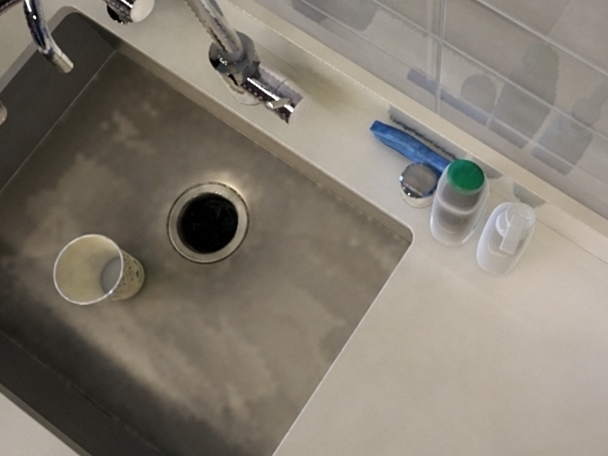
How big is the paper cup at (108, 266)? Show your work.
True span ≈ 11.3 cm
Edge pixels: (53, 274), (139, 262)
Apparent span = √((139 - 53)² + (274 - 262)²) = 87 px
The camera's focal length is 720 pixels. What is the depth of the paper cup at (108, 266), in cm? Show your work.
Distance = focal length · true span / apparent span = 720 · 11.3 / 87 = 93.5 cm
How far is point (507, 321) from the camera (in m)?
0.818
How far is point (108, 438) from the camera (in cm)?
88.8
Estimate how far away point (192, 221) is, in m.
1.070
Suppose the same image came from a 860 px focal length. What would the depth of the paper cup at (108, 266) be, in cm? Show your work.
Distance = focal length · true span / apparent span = 860 · 11.3 / 87 = 111.7 cm
